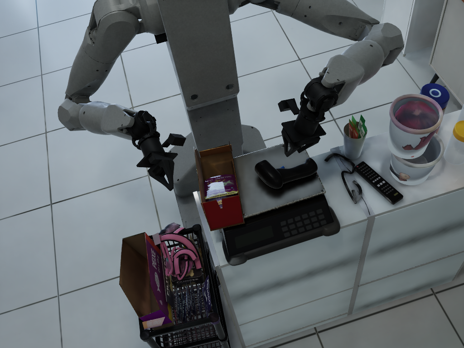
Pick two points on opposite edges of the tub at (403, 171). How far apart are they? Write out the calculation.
Actual size ≈ 17.6 cm
Edges: (391, 174), (444, 151)
Apparent size = √((444 - 391)² + (174 - 151)²) = 58 px
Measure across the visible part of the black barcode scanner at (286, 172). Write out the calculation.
Actual size ≈ 17.4 cm
Edges: (257, 174), (316, 171)
Apparent size = √((316 - 257)² + (174 - 171)²) = 59 px
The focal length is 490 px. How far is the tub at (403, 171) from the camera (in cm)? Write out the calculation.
Depth = focal length × actual size / apparent size = 490 × 17.6 / 58 = 148.7 cm
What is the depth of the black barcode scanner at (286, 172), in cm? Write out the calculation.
Depth = focal length × actual size / apparent size = 490 × 17.4 / 59 = 144.5 cm
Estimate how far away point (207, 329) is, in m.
2.245
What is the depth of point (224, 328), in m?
2.110
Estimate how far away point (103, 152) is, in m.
2.938
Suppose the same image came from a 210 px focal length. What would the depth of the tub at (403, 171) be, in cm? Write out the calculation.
Depth = focal length × actual size / apparent size = 210 × 17.6 / 58 = 63.7 cm
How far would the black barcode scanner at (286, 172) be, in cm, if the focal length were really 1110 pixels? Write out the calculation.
Depth = focal length × actual size / apparent size = 1110 × 17.4 / 59 = 327.4 cm
